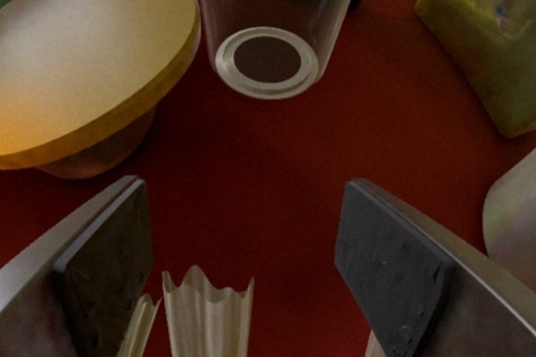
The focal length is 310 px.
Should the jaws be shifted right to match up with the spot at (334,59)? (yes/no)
yes

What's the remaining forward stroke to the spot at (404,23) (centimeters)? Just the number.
14.8

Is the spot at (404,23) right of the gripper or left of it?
right

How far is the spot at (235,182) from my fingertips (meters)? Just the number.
0.072

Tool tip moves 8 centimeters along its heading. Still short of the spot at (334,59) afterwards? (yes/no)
yes

